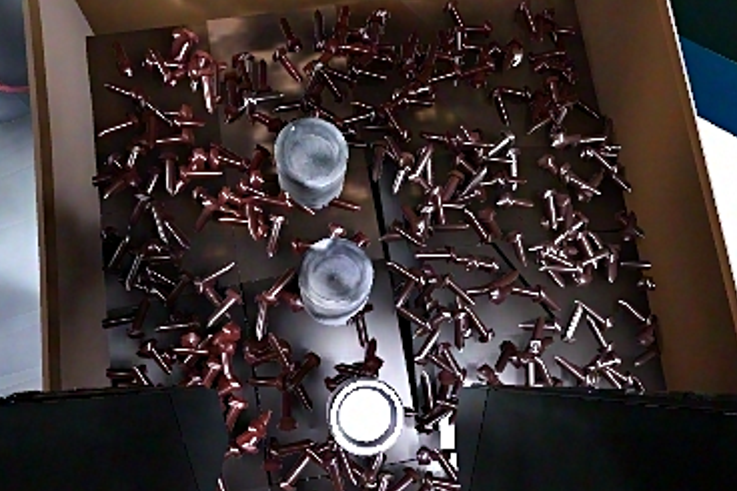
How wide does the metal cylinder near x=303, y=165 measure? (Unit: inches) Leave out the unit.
0.7

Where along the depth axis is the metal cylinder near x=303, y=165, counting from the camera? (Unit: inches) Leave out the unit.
5.4

